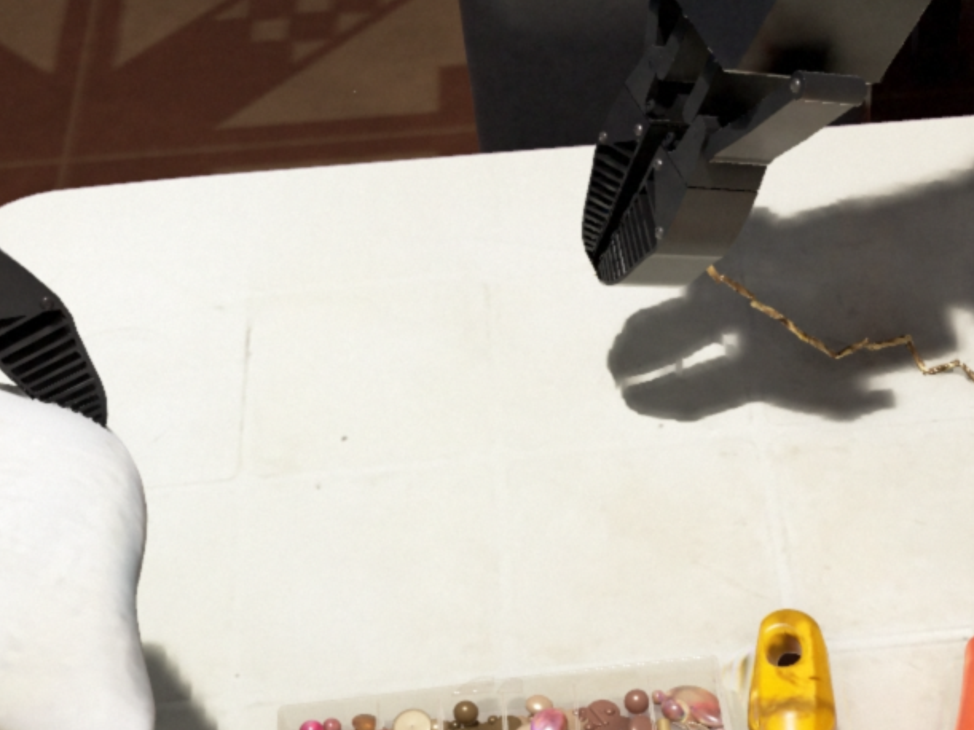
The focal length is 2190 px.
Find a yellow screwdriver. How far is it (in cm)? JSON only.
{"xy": [810, 722], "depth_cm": 65.4}
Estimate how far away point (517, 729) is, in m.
0.676
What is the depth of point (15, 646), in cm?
51.9
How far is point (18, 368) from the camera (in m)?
0.562
